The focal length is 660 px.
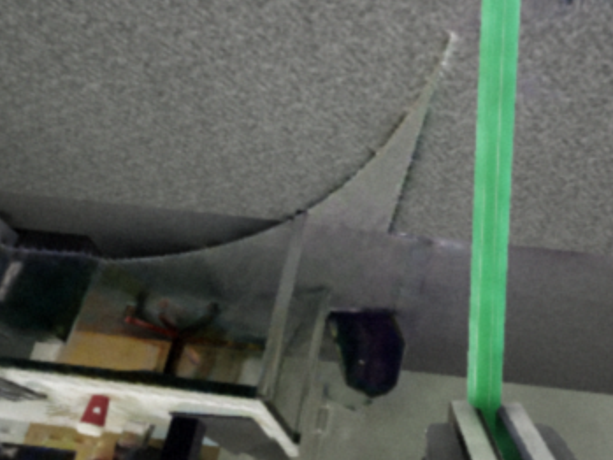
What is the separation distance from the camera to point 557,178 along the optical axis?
197.8cm

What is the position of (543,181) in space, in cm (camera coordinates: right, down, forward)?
(75.0, -15.2, 200.8)

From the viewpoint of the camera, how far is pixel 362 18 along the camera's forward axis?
5.250 ft

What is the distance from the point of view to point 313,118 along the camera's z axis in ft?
6.478

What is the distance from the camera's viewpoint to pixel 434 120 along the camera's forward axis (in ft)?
6.120

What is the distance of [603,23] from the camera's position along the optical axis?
1.450 metres

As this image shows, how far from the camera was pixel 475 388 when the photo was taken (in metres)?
0.150

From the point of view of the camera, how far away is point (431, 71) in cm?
170.1

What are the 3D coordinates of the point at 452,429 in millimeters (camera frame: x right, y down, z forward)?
(34, 46, 148)

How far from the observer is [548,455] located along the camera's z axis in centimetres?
12.7

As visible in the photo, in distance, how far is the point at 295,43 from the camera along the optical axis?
172.1 centimetres

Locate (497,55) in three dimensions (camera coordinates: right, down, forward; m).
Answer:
(0.041, -0.037, 0.138)
